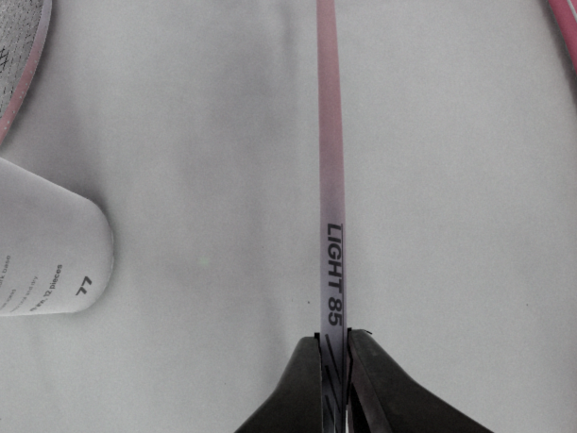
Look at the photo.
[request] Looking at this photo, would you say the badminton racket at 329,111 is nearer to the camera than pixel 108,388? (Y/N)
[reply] Y.
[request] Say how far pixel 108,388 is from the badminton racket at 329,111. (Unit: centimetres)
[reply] 17.2 centimetres.
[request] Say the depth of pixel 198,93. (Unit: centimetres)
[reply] 18.3 centimetres.
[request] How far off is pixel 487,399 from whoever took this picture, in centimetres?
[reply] 14.5 centimetres.
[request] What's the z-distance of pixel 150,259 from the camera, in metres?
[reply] 0.165 metres.
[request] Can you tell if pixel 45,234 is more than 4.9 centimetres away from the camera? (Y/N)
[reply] Y.
